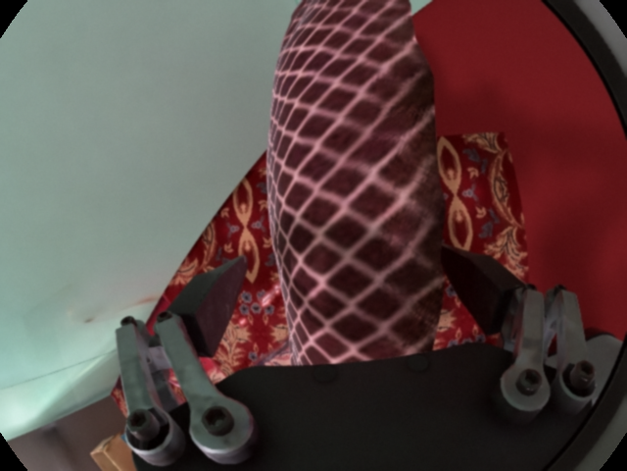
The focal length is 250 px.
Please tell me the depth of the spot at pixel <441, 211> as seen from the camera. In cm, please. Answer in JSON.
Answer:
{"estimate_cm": 7}
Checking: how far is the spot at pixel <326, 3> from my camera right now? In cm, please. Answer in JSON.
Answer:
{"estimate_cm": 10}
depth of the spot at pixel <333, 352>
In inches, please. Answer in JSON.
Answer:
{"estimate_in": 4}
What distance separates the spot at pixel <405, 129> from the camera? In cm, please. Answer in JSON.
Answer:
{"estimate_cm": 8}
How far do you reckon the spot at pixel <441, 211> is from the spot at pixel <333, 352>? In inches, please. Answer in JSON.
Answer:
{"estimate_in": 3}
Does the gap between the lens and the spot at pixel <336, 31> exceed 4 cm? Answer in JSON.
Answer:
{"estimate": true}
